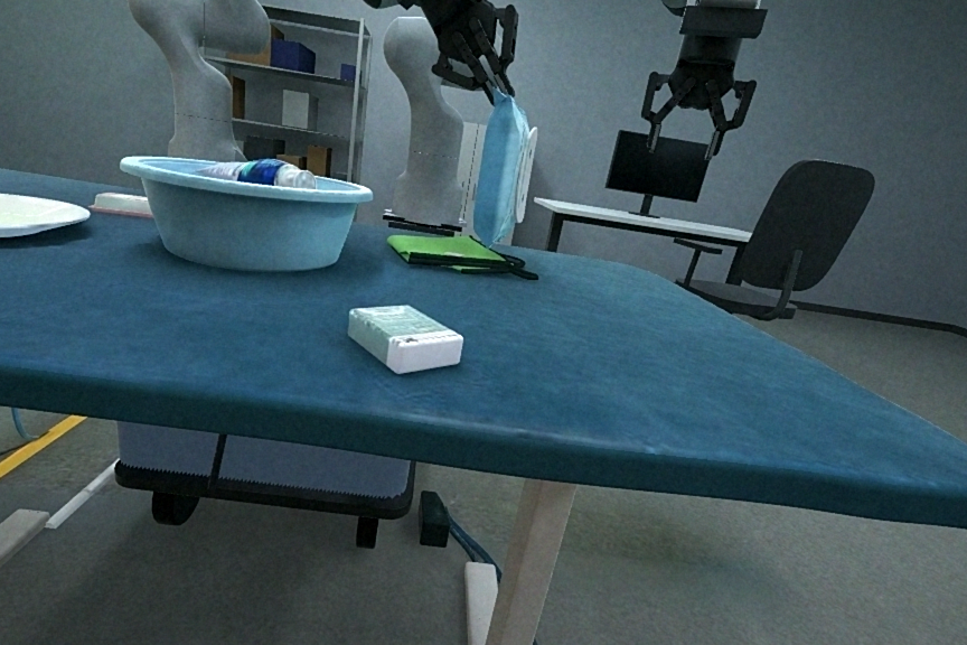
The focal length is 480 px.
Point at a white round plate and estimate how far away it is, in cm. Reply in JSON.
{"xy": [7, 222], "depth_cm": 51.4}
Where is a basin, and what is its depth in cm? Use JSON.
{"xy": [200, 206], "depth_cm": 45.3}
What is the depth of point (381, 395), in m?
0.288
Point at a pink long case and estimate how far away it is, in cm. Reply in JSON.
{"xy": [124, 202], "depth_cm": 66.3}
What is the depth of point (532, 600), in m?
0.715
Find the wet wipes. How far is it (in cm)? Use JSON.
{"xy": [499, 188], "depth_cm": 60.5}
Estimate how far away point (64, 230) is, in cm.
54.1
